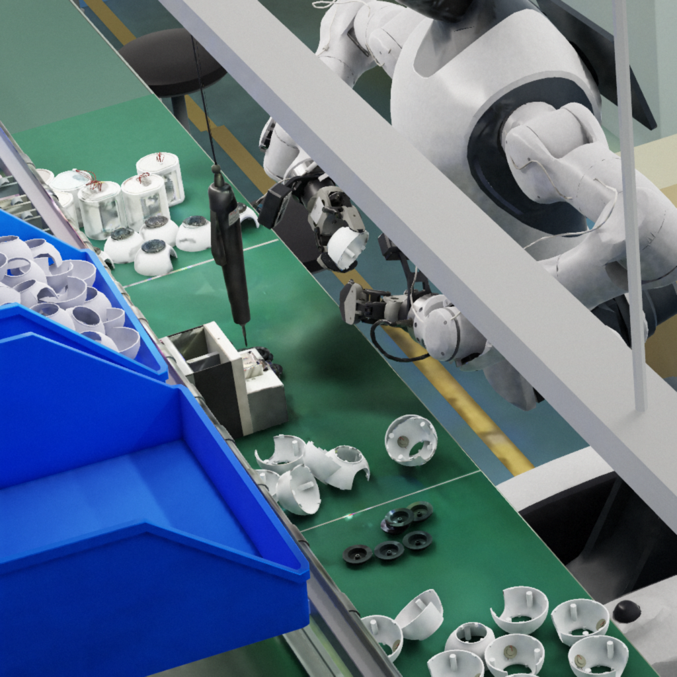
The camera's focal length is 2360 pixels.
Prompt: What depth would a depth sensor at the camera report for the black cylinder at 221,242 in meters?
Response: 3.53

Prompt: Report the depth value at the empty housing at 407,428. Give it in meters.
Response: 3.44

Prompt: The spot at 299,627 from the empty housing at 407,428, distance in meters?
Response: 0.72

Prompt: Which of the spot at 344,497 and the spot at 299,627 is the camera farther from?
Response: spot at 344,497

Prompt: Do you think the spot at 562,653 or the spot at 659,172 is closer to the camera?
Response: spot at 562,653

Prompt: Say the depth of the spot at 500,525. Give it in meters.
Response: 3.29

Prompt: Is the separation between the spot at 66,533 and the camera under 1.2 m?
Response: No.

Prompt: Distance of the spot at 659,172 relative to the black cylinder at 221,242 in meters?
Response: 1.89

